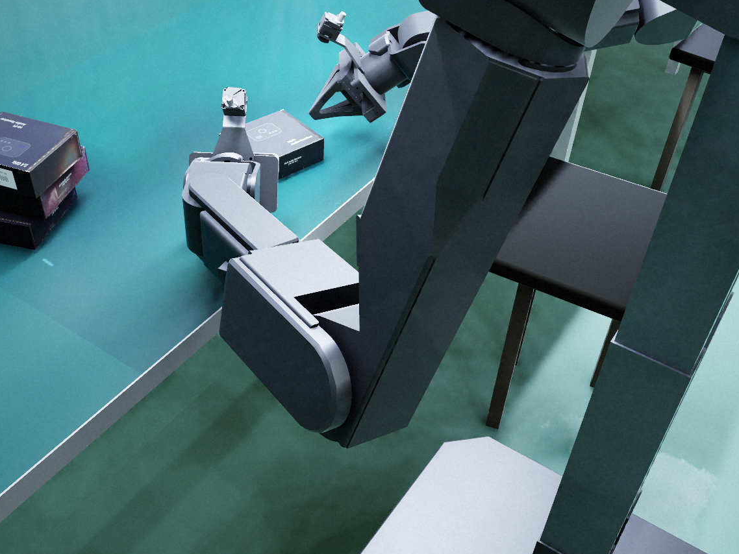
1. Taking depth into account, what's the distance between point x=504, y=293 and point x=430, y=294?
The segment joining point x=504, y=293 and point x=430, y=294 has a length of 66.0 inches.
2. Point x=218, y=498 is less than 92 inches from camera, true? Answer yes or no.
Yes.
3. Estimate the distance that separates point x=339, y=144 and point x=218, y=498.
Point x=339, y=144 and point x=218, y=498 sit about 34.3 inches from each other.
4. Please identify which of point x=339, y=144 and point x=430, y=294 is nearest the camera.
The nearer to the camera, of point x=339, y=144 and point x=430, y=294, is point x=430, y=294.
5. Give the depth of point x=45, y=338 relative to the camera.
Along the camera's viewing axis, point x=45, y=338 is 33.9 inches out.
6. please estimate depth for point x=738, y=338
The z-distance from the camera to point x=738, y=338 is 83.2 inches.
